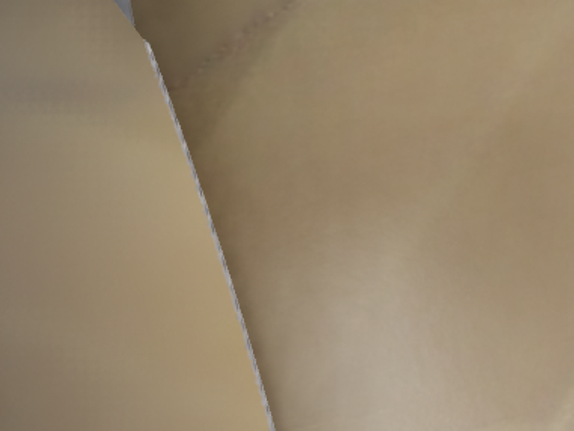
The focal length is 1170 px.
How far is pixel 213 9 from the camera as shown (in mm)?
769

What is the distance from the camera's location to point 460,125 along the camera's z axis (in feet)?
2.500

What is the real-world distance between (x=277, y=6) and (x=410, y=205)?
15.7 centimetres

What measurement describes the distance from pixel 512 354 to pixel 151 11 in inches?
12.76

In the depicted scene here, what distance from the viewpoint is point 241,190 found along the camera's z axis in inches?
30.03

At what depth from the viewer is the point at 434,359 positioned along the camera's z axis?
0.755m

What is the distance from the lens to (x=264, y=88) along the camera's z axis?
2.512 ft

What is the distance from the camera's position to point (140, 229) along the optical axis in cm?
39.9

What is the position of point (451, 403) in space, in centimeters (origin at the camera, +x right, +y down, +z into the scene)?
(10.5, 12.0, 75.4)

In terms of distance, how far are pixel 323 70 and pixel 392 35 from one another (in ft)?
0.165

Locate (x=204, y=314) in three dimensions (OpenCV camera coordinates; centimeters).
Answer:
(-3.7, 4.3, 51.4)

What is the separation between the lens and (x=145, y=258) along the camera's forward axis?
1.271 ft

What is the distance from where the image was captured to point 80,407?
0.233 metres

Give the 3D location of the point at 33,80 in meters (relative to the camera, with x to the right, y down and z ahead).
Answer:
(-0.064, -0.034, 0.294)

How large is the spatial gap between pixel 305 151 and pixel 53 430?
564 millimetres

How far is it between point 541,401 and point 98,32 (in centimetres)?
41.5

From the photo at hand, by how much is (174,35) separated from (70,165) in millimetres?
476

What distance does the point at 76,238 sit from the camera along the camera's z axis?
281 mm
